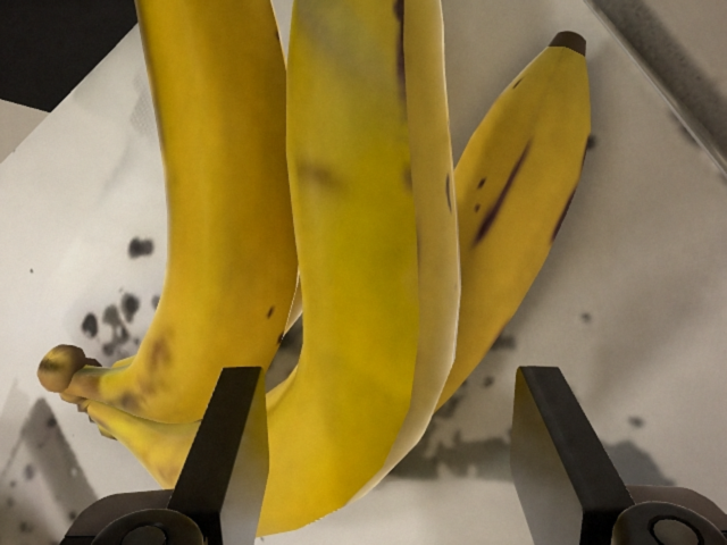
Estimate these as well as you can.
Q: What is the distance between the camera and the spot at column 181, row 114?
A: Approx. 16.2 cm.
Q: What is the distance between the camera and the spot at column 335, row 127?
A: Approx. 12.9 cm.
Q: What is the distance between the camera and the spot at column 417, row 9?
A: Approx. 13.1 cm.
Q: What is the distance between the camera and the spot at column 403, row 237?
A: Approx. 13.2 cm.
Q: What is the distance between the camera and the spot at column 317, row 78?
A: Approx. 12.9 cm.
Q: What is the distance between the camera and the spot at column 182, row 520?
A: Approx. 7.6 cm.
